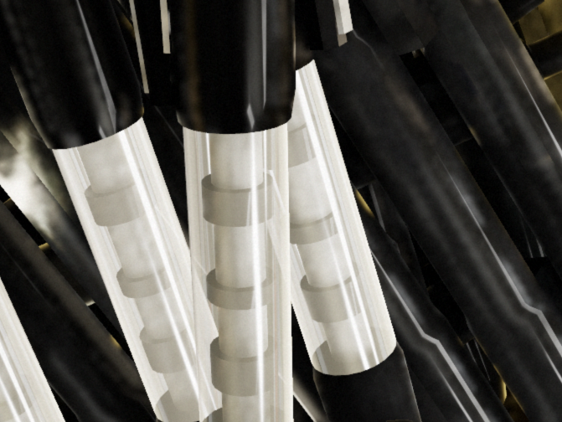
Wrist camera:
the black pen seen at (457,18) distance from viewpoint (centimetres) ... 11.1
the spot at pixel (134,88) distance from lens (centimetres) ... 10.6
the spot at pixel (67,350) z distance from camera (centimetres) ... 12.5
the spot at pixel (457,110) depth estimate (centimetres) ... 12.1
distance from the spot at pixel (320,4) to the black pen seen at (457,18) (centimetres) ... 1.8
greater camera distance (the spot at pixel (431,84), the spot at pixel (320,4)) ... spot at pixel (431,84)
